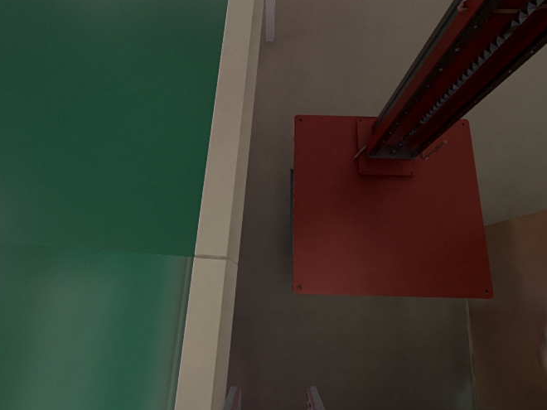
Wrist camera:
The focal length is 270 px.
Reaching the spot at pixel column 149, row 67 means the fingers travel 6.2 inches left, 13.0 inches up and 6.2 inches forward.
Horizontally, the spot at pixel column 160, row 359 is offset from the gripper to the left.
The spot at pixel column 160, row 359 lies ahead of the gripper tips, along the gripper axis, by 4.2 inches.
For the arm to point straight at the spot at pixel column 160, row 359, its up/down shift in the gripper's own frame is 0.6 inches down.
